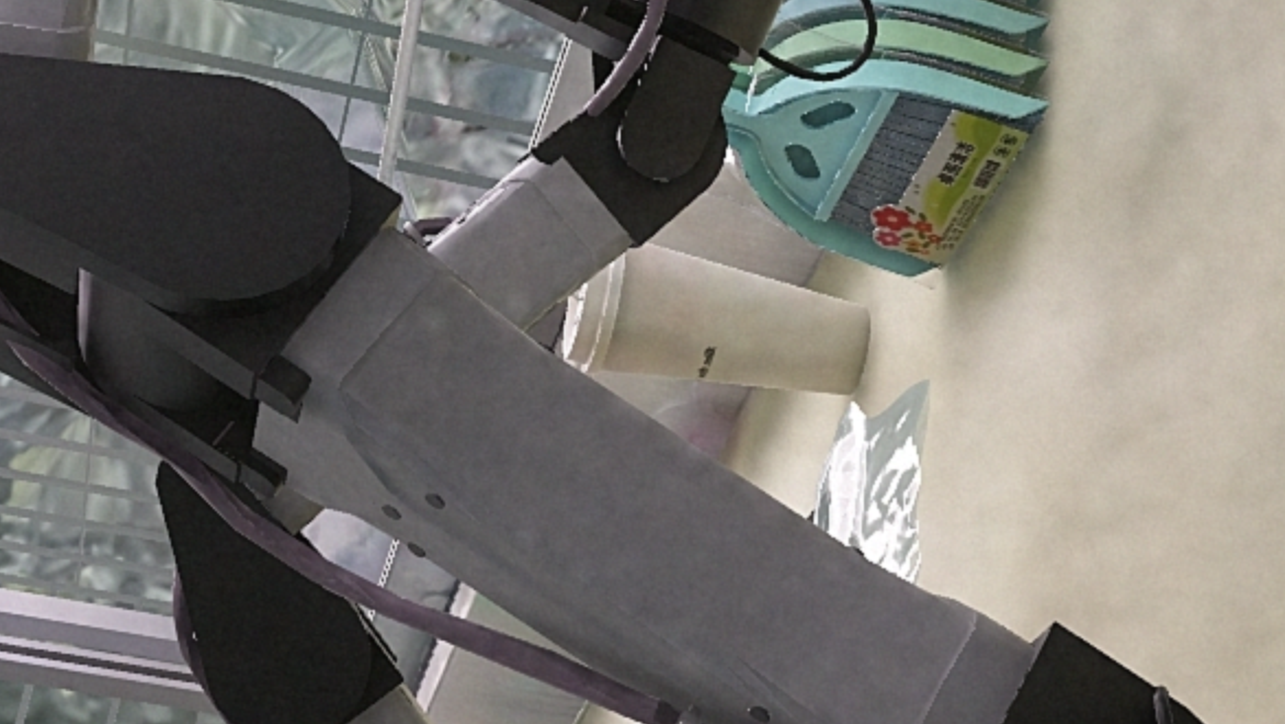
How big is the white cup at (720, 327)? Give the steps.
Real size: about 16.1 cm
Endpoints: (618, 305), (865, 360)
Apparent size = sqrt((865 - 618)^2 + (360 - 305)^2) = 253 px
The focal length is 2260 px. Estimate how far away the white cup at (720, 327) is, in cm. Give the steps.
Distance = focal length * real size / apparent size = 2260 * 16.1 / 253 = 143.8 cm
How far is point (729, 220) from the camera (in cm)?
155.4
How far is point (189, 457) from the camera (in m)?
0.594
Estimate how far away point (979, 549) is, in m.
1.117
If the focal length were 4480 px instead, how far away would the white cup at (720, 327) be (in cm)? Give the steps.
Distance = focal length * real size / apparent size = 4480 * 16.1 / 253 = 285.1 cm
